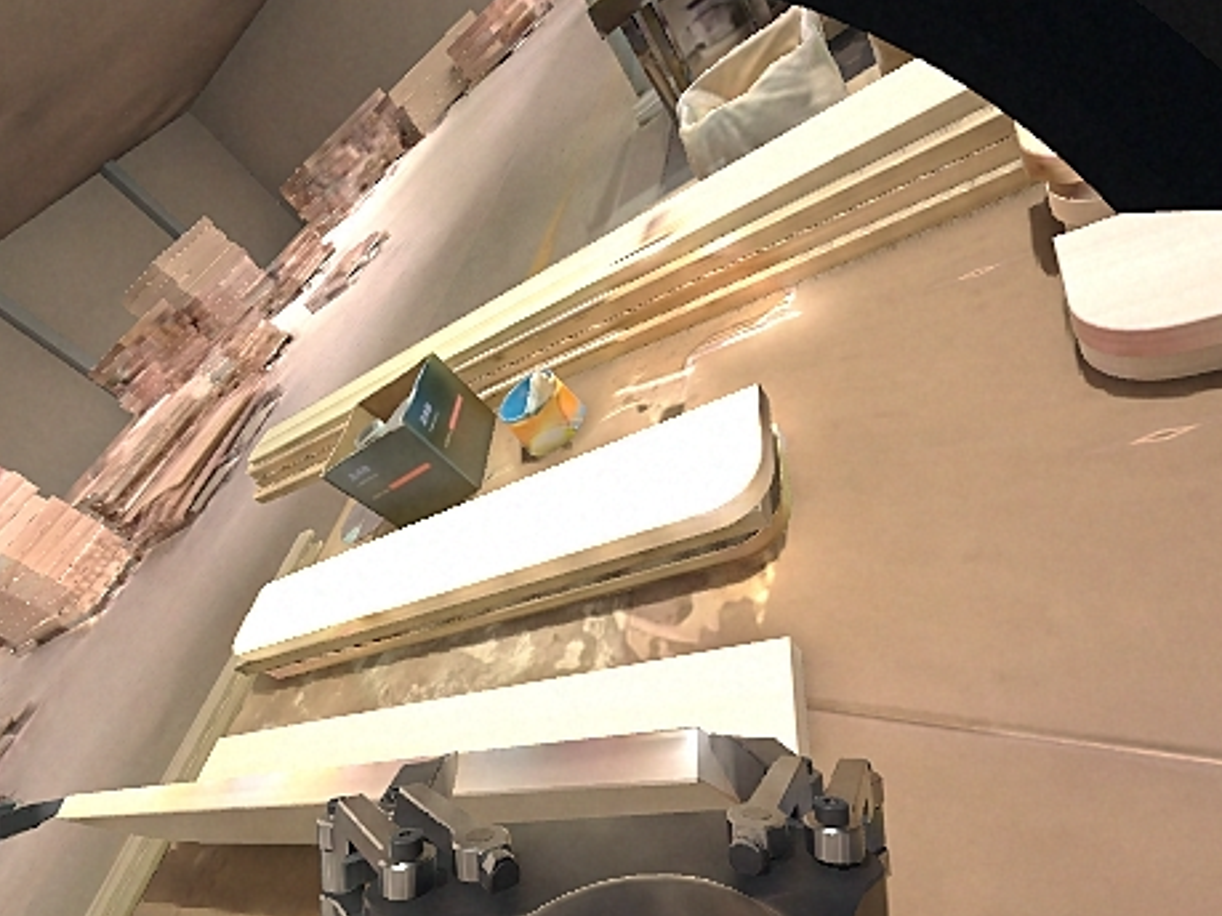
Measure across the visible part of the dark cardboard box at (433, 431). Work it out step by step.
Physical span: about 18.2 cm
Endpoints: (362, 503), (473, 391)
Apparent span = sqrt((473 - 362)^2 + (503 - 391)^2) = 158 px
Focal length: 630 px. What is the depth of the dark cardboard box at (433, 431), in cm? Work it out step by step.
Distance from the camera = focal length * physical span / apparent span = 630 * 18.2 / 158 = 72.6 cm
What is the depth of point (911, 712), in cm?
29.1
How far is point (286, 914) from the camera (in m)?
0.47
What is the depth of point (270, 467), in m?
1.12
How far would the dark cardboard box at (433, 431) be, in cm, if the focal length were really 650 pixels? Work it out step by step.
Distance from the camera = focal length * physical span / apparent span = 650 * 18.2 / 158 = 74.9 cm
